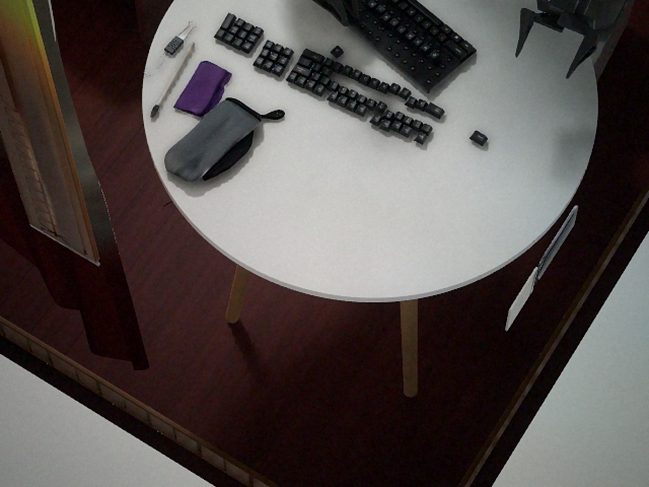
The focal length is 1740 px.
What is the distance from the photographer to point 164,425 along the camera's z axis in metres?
3.495

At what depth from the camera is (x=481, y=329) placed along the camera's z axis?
12.042 ft

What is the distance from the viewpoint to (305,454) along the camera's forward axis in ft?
11.625

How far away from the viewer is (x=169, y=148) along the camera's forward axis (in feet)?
9.859

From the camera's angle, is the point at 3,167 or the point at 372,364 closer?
the point at 3,167

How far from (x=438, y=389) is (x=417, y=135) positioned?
2.565ft

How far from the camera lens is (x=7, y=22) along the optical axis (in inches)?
91.66

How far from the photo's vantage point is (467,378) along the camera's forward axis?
3.620m

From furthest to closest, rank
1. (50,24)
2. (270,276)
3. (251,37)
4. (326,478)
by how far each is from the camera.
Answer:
(326,478)
(251,37)
(270,276)
(50,24)

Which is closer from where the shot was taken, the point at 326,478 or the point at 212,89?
the point at 212,89

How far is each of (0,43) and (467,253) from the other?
0.901 m

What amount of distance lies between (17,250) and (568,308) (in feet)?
3.786

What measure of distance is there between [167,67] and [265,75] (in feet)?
0.570

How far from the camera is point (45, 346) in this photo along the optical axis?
3.548 meters

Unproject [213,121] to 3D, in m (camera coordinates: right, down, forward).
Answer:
(-0.192, -0.211, 3.002)

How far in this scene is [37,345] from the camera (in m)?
3.557

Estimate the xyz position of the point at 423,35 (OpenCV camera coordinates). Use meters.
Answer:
(0.177, -0.372, 3.100)
